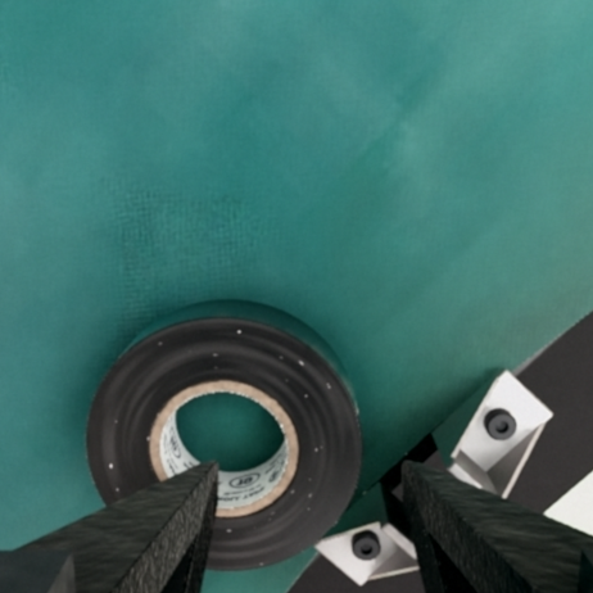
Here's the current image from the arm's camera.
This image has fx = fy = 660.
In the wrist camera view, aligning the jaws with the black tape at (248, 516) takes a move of 16 mm left and 14 mm down.
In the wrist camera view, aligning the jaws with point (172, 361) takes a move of 33 mm left and 28 mm up.
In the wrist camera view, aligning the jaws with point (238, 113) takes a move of 18 mm left and 87 mm up.
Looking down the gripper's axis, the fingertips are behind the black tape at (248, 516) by 15 mm.
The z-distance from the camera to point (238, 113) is 164 mm.
